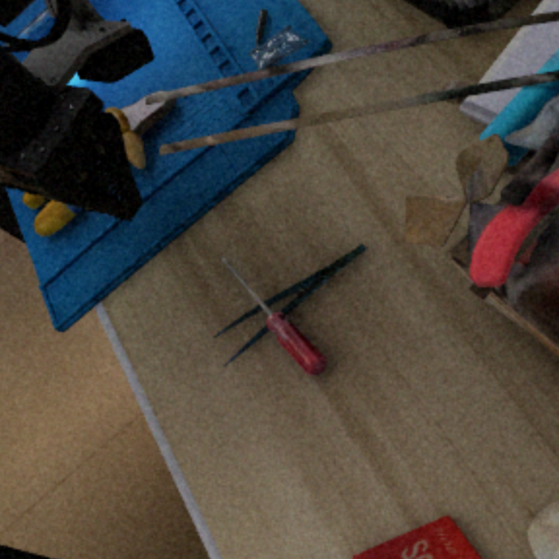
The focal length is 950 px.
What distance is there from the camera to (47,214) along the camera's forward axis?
30.64 inches

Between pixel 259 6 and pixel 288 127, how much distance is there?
27.7 cm

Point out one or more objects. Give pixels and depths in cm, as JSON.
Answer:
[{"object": "red handle screwdriver", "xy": [297, 344], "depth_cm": 59.7}]

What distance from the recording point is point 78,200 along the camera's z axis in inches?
24.64

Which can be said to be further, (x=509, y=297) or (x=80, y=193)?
(x=80, y=193)

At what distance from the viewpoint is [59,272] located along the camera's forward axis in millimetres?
762

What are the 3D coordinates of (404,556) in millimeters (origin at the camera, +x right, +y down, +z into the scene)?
(68, 149, 510)

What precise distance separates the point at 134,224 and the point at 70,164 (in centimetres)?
14.5

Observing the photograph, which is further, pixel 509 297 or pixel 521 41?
pixel 521 41

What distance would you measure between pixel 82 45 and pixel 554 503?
39.9 centimetres

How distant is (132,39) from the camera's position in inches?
25.11

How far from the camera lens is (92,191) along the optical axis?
25.39 inches

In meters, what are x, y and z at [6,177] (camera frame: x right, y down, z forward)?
(-0.175, -0.066, 0.632)

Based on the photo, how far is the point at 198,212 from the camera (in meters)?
0.71

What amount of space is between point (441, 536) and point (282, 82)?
36.7 centimetres

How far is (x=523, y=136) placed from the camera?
1.668 ft

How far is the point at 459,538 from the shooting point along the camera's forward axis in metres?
0.50
